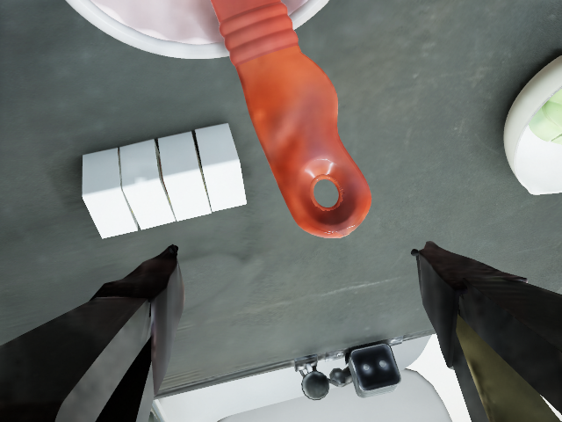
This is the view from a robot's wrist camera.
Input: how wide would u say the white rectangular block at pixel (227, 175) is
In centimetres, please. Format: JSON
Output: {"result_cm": 2.1}
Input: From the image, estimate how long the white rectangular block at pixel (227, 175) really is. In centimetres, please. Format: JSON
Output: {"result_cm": 5.0}
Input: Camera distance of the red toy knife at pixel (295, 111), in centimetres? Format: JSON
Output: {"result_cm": 18.0}
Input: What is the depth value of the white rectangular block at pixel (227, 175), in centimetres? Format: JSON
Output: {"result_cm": 33.0}
